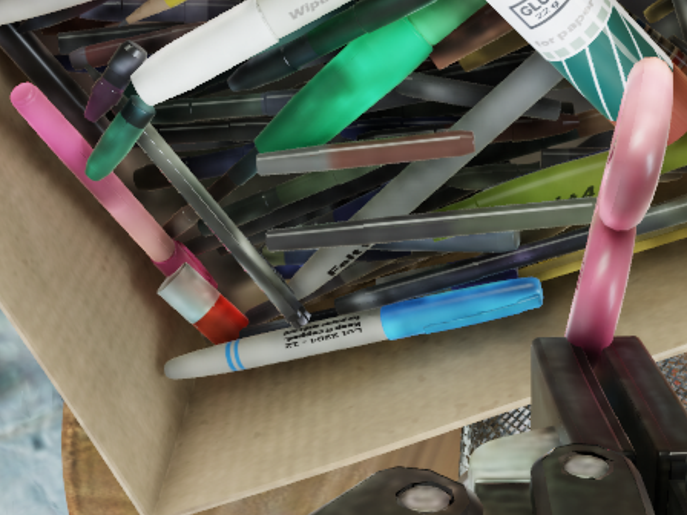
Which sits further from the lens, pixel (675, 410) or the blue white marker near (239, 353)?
the blue white marker near (239, 353)

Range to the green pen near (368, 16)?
33.0 centimetres from the camera.

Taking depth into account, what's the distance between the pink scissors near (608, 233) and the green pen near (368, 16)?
Close to 18.5 centimetres.

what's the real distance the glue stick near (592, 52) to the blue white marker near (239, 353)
Looks like 15.9 centimetres.

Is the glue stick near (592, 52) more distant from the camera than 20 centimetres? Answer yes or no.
yes

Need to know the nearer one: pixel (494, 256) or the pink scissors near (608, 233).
The pink scissors near (608, 233), by the look of it.

